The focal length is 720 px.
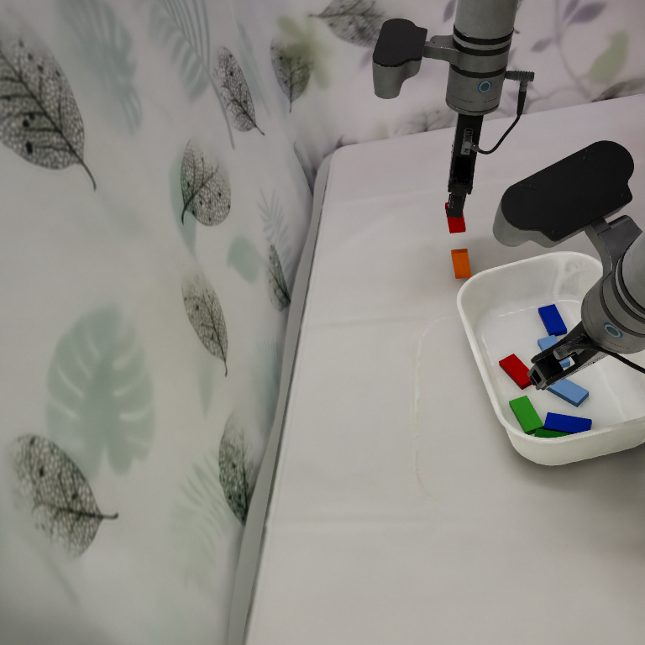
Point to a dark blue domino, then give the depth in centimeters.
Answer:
(547,314), 81.3 centimeters

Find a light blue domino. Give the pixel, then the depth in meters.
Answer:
(558, 388), 0.739 meters

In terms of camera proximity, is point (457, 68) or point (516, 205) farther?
point (457, 68)

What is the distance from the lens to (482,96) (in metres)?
0.728

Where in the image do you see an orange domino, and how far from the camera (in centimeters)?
(464, 272), 89.9 centimeters

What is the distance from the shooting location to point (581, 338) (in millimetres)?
529

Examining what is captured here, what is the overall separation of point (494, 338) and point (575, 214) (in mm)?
367

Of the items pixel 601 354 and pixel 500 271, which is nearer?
pixel 601 354

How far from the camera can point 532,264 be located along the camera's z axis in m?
0.811

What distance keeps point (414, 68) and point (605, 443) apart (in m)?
0.400

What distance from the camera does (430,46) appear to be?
2.345 ft

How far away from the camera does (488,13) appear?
666 millimetres

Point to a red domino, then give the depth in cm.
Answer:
(507, 364), 77.9 cm

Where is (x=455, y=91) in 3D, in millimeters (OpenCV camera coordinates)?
(136, -237, 736)

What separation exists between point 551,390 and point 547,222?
326mm

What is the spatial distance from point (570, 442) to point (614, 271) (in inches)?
9.65

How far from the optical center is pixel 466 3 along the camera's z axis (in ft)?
2.202

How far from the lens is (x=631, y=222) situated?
46.7 centimetres

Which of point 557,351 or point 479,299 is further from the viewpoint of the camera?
point 479,299

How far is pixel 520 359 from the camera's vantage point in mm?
789

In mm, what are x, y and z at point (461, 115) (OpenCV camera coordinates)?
(146, -217, 754)

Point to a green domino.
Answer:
(525, 418)
